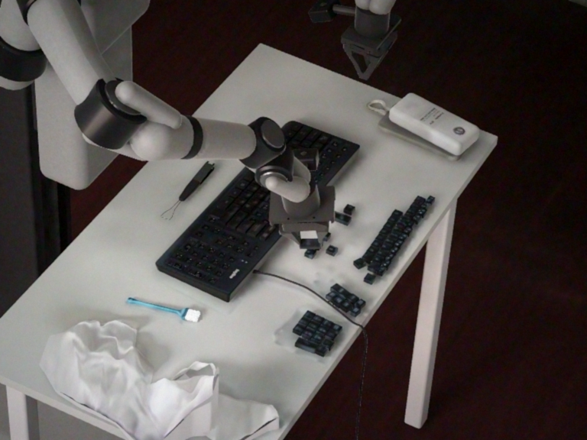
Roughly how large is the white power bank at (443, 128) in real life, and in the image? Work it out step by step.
Real size ≈ 15.3 cm
Edge pixels: (395, 103), (472, 144)
Size in the image = √((472 - 395)² + (144 - 103)²) = 87 px
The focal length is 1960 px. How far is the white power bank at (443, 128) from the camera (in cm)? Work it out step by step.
Distance = focal length × real size / size in the image = 1960 × 15.3 / 87 = 344.7 cm
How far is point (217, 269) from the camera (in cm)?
312.4
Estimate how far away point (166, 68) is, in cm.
465.4
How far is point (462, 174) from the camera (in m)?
3.335
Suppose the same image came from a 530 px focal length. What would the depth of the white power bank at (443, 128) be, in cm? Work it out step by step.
Distance = focal length × real size / size in the image = 530 × 15.3 / 87 = 93.2 cm
